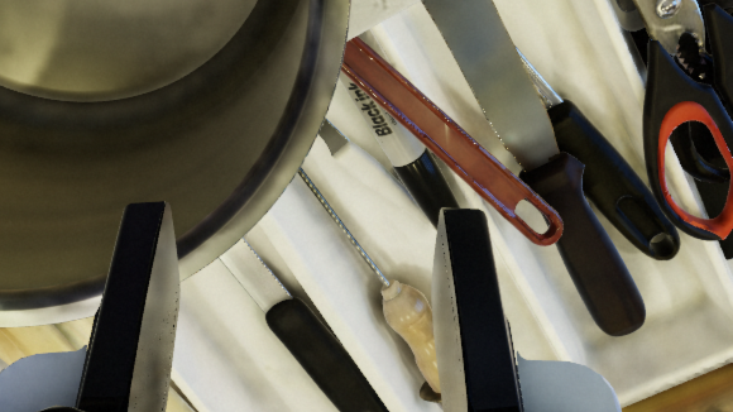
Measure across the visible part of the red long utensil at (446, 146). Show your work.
True span ≈ 1.8 cm
Edge pixels: (437, 157), (463, 128)
Span in pixels = √((463 − 437)² + (157 − 128)²) = 39 px
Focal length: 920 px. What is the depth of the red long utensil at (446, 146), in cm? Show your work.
Distance from the camera = focal length × true span / span in pixels = 920 × 1.8 / 39 = 42.5 cm
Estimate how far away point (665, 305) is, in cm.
53.6
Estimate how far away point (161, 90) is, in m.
0.304
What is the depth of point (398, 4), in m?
0.296
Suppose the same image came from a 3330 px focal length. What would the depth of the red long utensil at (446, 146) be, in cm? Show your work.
Distance from the camera = focal length × true span / span in pixels = 3330 × 1.8 / 39 = 153.7 cm
